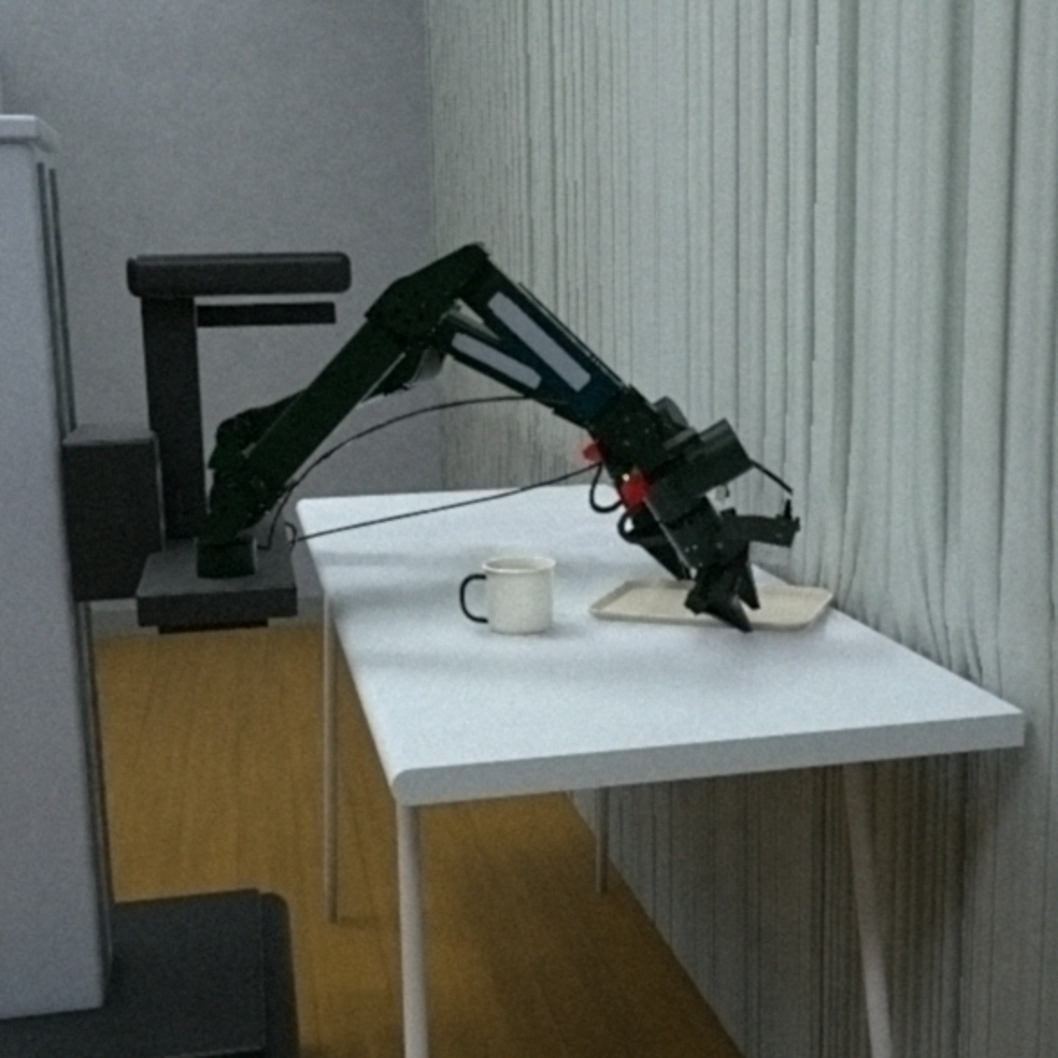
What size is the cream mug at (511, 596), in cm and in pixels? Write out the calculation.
Actual size: about 10.0 cm
Opposite edges: (460, 596), (553, 596)
Size in the image = 553 - 460 = 93 px
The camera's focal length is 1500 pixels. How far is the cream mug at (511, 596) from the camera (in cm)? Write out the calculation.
Depth = focal length * actual size / size in the image = 1500 * 10.0 / 93 = 161.3 cm
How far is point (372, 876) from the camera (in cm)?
282.8
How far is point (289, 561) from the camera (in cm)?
161.2
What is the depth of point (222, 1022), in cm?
173.3
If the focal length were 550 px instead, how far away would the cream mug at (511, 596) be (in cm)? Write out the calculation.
Depth = focal length * actual size / size in the image = 550 * 10.0 / 93 = 59.1 cm
